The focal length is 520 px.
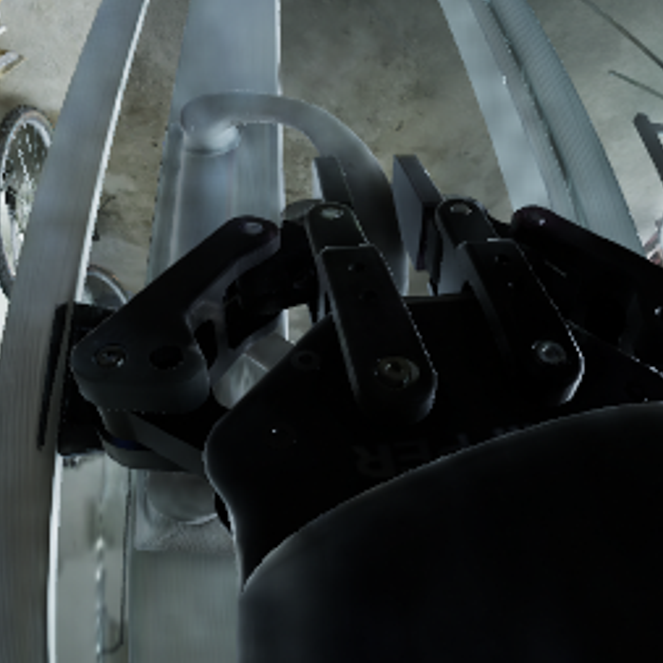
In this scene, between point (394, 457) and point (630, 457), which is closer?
point (630, 457)

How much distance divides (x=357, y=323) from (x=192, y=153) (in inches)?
6.22

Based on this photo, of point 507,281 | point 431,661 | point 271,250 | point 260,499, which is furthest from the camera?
point 271,250

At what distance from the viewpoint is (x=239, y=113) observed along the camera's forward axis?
0.620ft

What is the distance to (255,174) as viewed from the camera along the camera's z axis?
0.709 feet

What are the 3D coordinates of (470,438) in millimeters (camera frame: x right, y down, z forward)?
(20, 16, 75)

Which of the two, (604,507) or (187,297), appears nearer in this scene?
(604,507)

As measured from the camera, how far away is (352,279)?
0.09 metres

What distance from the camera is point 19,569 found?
24.1 cm

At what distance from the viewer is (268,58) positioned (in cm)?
25.2

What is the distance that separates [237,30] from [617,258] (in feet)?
0.82

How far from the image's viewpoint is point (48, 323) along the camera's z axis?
29.3 centimetres

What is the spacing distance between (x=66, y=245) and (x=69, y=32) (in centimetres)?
126.8

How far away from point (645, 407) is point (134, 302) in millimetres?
84

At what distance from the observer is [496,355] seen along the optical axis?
8.9 cm

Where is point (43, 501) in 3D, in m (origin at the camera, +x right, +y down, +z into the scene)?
(-0.158, 0.103, 0.256)

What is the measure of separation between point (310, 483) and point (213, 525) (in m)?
0.11

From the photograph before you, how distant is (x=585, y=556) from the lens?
34 millimetres

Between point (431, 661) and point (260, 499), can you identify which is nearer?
point (431, 661)

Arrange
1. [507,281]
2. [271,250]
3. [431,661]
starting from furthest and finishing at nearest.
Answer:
[271,250] → [507,281] → [431,661]

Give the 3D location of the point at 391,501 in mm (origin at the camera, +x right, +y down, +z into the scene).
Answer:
(5, 15, 45)

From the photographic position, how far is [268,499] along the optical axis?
0.07 meters
